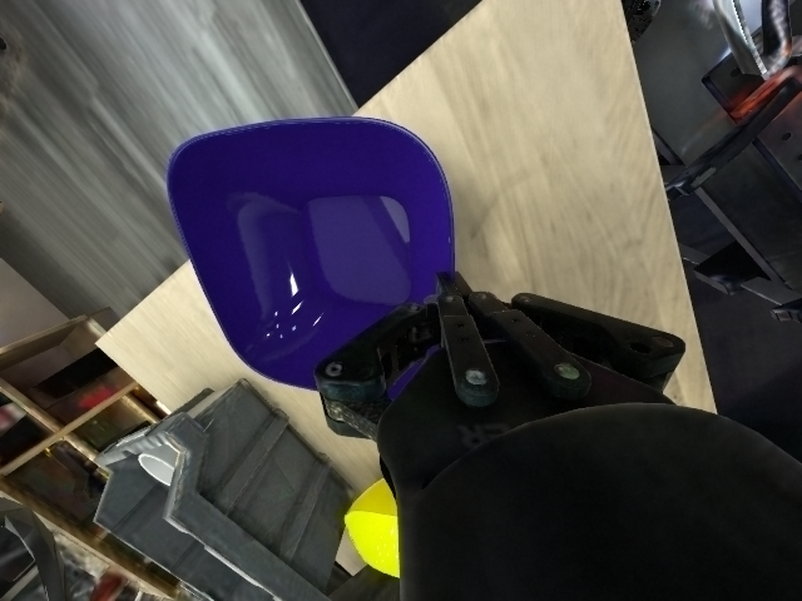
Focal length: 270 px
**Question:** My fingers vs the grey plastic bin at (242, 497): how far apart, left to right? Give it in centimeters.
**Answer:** Left by 23.8 cm.

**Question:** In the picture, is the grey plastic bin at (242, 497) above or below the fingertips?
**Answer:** Below.

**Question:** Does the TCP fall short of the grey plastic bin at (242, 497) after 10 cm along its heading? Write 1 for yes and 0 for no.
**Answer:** 0

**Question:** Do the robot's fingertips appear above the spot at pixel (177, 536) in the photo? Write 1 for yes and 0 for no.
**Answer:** 1.

